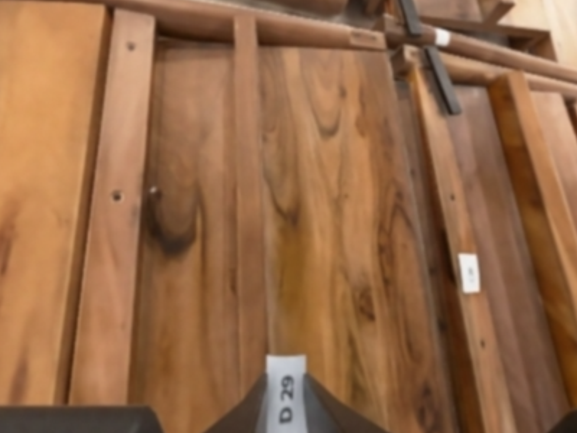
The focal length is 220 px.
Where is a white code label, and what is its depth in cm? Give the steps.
Pixel: (470, 280)
Endpoints: (467, 255), (472, 291)
Span in the image = √((472 - 467)² + (291 - 255)²) = 36 px
Physical span ≈ 3.9 cm
Depth = focal length × physical span / span in the image = 220 × 3.9 / 36 = 23.8 cm
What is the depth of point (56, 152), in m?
0.175
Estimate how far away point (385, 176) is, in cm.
24.2
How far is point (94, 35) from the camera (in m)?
0.201
